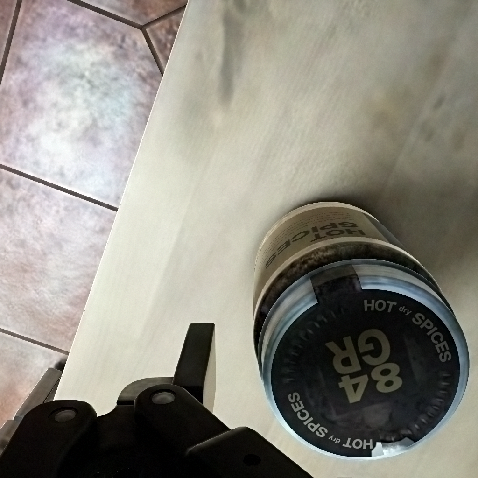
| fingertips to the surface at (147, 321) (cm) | 9 |
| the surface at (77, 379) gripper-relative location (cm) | left by 10, then down by 5, then forward by 6 |
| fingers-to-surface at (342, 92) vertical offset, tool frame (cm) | up by 7 |
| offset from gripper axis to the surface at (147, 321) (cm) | left by 7, then down by 2 |
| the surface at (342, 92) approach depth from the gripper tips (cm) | 6 |
